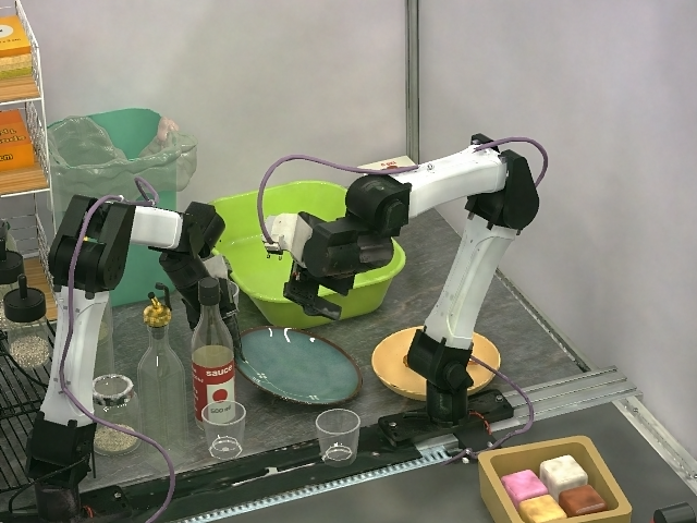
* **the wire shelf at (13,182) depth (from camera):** 4.06 metres
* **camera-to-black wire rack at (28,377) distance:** 3.67 metres
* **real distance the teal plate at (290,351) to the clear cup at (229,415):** 0.22 metres
